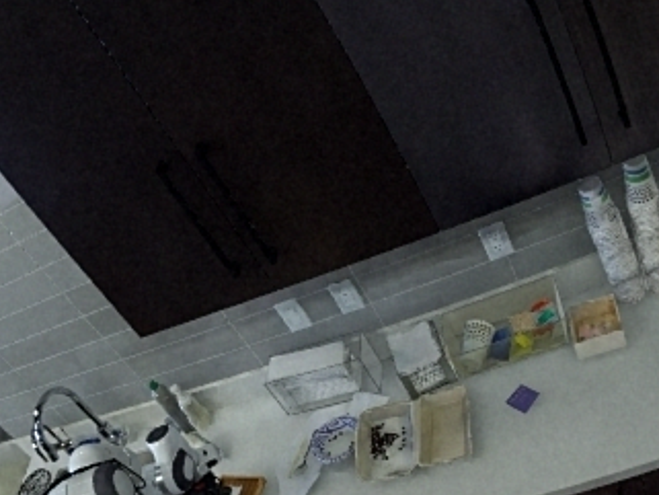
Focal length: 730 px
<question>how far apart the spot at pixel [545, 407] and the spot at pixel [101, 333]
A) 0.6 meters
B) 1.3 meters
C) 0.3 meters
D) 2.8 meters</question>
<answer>B</answer>
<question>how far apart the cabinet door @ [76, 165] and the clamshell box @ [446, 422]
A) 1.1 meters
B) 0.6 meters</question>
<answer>A</answer>
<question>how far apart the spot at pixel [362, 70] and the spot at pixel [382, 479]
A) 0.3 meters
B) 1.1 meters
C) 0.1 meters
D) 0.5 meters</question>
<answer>B</answer>
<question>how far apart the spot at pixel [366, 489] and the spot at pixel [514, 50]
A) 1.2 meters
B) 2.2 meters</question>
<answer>A</answer>
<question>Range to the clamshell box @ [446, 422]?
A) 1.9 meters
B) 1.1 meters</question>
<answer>A</answer>
